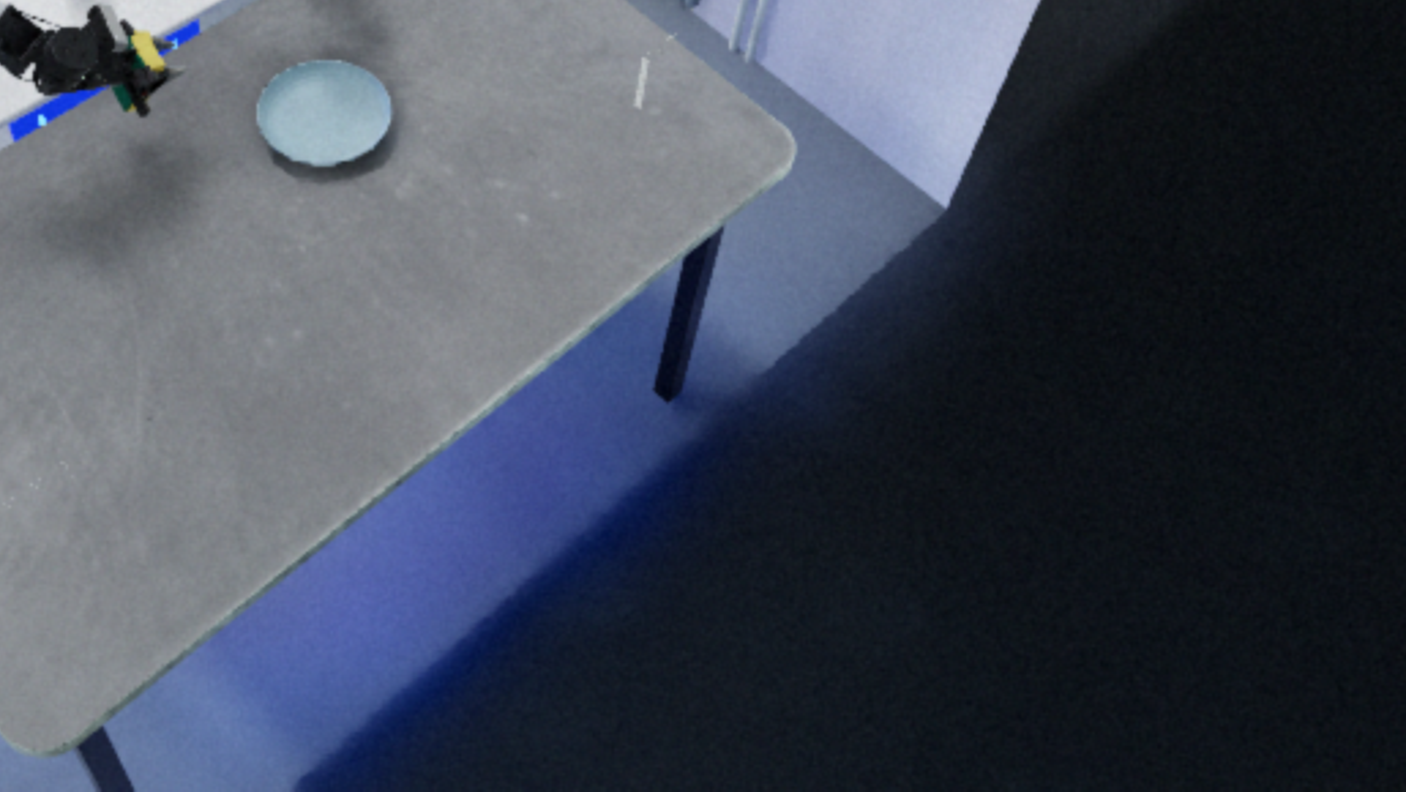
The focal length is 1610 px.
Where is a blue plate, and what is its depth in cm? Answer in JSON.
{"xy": [342, 107], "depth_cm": 239.8}
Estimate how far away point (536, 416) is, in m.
2.99
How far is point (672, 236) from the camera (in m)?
2.33
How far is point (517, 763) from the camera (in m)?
2.61
